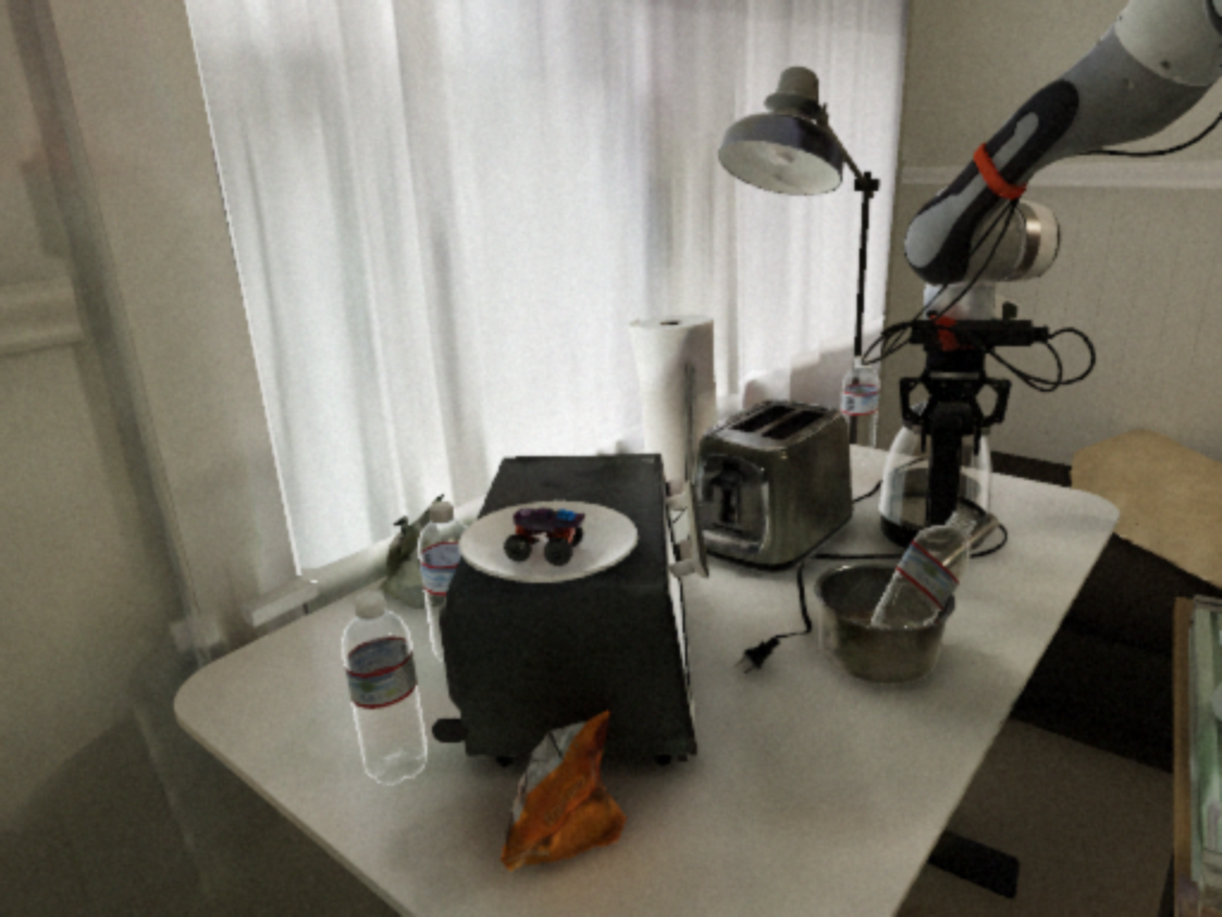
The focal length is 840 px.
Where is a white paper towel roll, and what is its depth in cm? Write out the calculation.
Location: (686, 345)
Edges: (642, 405), (715, 401)
Span in pixels = sqrt((715 - 642)^2 + (405 - 401)^2) = 73 px
Actual span ≈ 12.4 cm
Depth = focal length * actual span / span in pixels = 840 * 12.4 / 73 = 142.7 cm
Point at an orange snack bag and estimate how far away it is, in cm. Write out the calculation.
Location: (559, 774)
Edges: (545, 735), (567, 858)
Span in pixels = sqrt((567 - 545)^2 + (858 - 735)^2) = 125 px
Actual span ≈ 10.7 cm
Depth = focal length * actual span / span in pixels = 840 * 10.7 / 125 = 71.9 cm
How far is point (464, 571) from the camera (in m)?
0.799
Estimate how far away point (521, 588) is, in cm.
76.5
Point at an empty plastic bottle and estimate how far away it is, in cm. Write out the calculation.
Location: (934, 579)
Edges: (900, 561), (955, 589)
Span in pixels = sqrt((955 - 900)^2 + (589 - 561)^2) = 62 px
Actual span ≈ 7.2 cm
Depth = focal length * actual span / span in pixels = 840 * 7.2 / 62 = 97.5 cm
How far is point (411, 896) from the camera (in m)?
0.704
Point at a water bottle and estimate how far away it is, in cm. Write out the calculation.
Location: (395, 724)
Edges: (351, 704), (417, 693)
Span in pixels = sqrt((417 - 351)^2 + (704 - 693)^2) = 67 px
Actual span ≈ 6.1 cm
Depth = focal length * actual span / span in pixels = 840 * 6.1 / 67 = 76.5 cm
